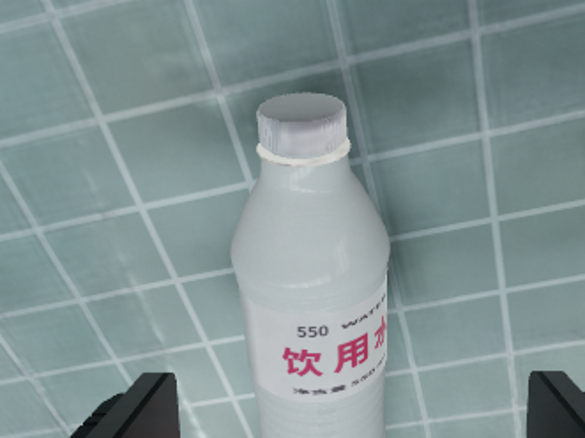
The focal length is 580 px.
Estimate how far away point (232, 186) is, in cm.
24.1
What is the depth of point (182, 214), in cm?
24.8
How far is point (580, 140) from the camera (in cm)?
23.0
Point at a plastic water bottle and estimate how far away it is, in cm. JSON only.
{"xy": [317, 214], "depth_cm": 19.1}
